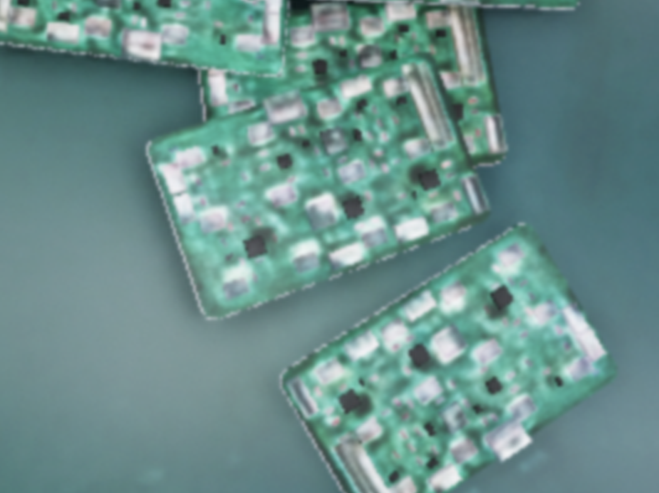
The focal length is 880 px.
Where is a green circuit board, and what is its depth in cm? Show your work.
Position in the image: (471, 380)
Endpoints: (324, 458), (576, 301)
Apparent span = √((576 - 324)² + (458 - 301)²) = 297 px
Physical span ≈ 7.1 cm
Distance = focal length × physical span / apparent span = 880 × 7.1 / 297 = 21.0 cm
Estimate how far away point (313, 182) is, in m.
0.206
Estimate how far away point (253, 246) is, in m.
0.201
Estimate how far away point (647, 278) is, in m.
0.219
